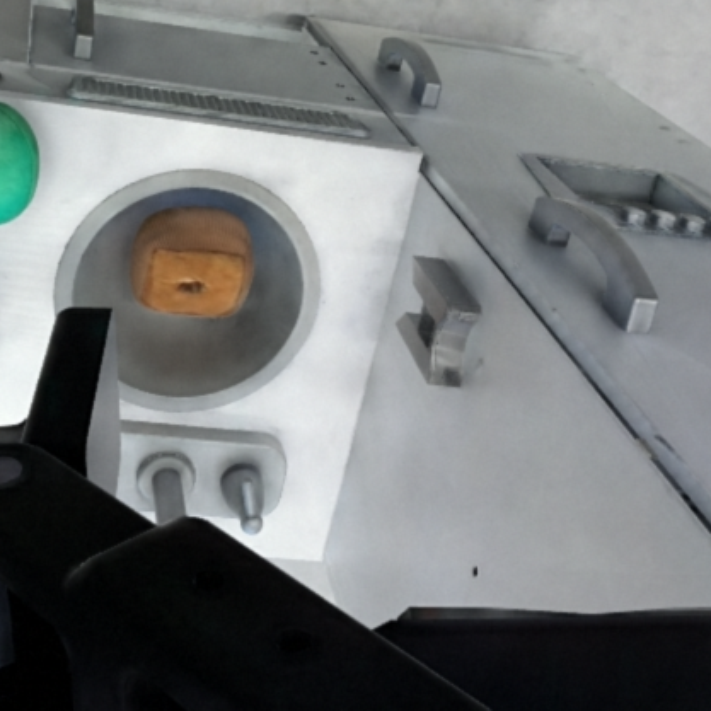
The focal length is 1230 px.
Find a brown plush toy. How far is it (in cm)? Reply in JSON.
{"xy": [176, 280], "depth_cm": 76.2}
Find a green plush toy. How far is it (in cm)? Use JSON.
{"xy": [0, 173], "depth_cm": 65.9}
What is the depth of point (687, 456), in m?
0.452
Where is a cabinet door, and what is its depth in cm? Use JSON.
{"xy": [300, 69], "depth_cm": 91.0}
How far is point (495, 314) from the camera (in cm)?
61.7
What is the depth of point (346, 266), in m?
0.769
